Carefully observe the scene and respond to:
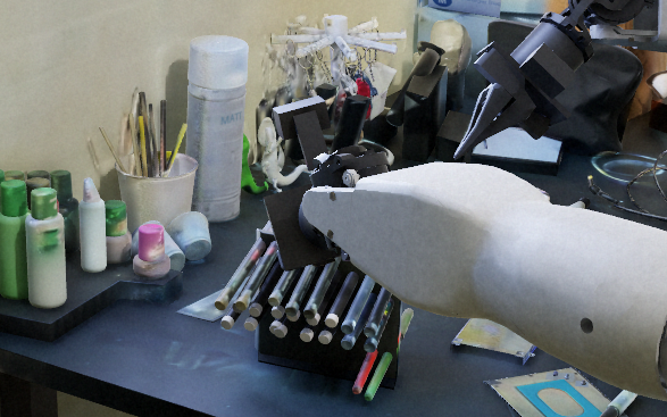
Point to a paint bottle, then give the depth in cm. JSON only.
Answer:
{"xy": [152, 255], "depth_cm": 156.2}

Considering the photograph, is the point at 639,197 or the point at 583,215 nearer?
the point at 583,215

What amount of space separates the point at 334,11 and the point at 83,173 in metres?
0.548

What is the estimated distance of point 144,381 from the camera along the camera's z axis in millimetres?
1400

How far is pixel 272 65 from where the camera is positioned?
6.453ft

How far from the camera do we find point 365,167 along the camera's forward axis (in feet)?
3.811

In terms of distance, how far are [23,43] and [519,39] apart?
0.789 metres

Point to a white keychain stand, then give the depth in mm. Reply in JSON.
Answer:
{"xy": [358, 92], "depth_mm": 1937}

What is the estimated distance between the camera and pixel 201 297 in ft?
5.175

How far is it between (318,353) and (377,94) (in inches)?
25.24

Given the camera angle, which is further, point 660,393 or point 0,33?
point 0,33

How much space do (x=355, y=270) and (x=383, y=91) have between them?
66.8 centimetres

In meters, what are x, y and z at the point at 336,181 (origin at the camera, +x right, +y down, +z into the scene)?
(0.003, -0.021, 1.161)

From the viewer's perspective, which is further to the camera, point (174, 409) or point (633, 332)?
point (174, 409)

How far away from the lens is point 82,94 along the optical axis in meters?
1.636

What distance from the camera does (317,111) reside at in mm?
1304

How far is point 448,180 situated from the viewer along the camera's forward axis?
3.588ft

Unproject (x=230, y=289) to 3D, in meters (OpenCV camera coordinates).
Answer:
(-0.092, 0.071, 1.363)

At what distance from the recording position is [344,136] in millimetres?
1910
